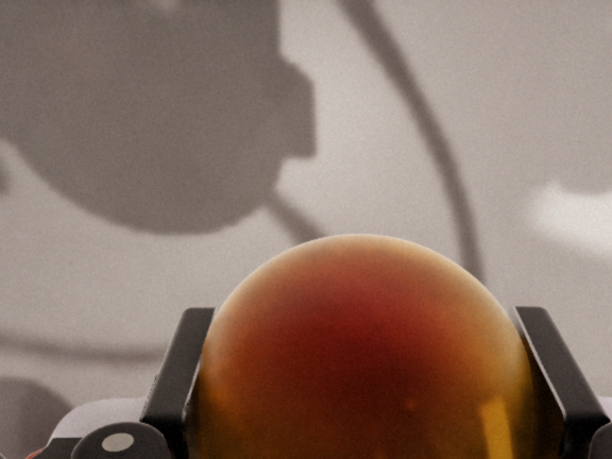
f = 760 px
Where along the depth axis is point column 292, row 187, counting from the camera?
Answer: 195 mm
Where along the depth axis is point column 431, row 73, counting from the camera?
Answer: 183 mm
Where along the depth axis is point column 112, row 238, counting from the camera?
Answer: 201 mm
Where along the depth axis is point column 259, row 53, counting from the camera?
Answer: 182 mm
